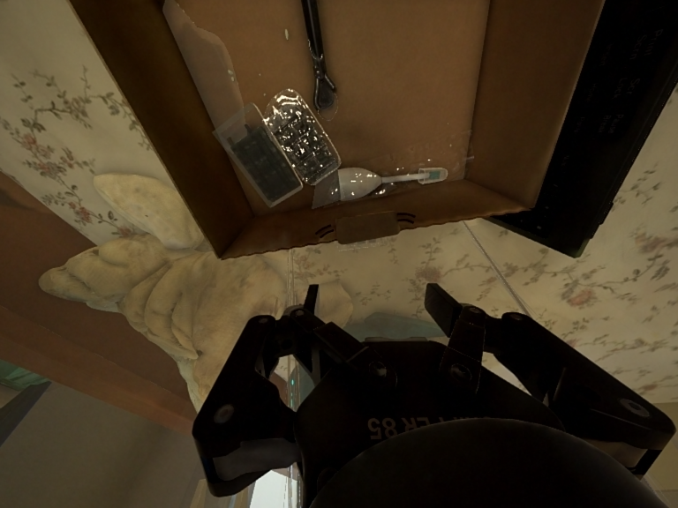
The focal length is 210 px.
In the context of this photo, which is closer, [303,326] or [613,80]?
[303,326]

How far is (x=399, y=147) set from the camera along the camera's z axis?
0.751 ft

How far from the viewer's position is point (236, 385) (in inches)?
2.77

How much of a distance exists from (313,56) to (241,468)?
267 millimetres

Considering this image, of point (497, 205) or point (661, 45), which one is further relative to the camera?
point (497, 205)

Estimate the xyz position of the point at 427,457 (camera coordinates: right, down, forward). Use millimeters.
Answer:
(14, 33, 33)

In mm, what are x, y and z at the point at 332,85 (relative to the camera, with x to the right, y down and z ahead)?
(-6, -158, 193)

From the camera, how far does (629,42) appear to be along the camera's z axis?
0.123 metres

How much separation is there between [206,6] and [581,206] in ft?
1.134

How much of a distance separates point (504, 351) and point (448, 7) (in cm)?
26.8

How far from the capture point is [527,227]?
7.96 inches

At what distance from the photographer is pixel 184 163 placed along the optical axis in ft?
0.560

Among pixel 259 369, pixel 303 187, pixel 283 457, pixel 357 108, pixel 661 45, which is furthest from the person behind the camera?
pixel 303 187

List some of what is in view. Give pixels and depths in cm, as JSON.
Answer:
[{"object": "razor", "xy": [310, 11], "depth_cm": 16.5}]

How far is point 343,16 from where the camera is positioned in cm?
17.5

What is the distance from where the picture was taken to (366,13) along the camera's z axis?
17.5cm

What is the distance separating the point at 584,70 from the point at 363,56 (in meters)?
0.165

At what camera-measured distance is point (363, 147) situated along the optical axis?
22.8cm
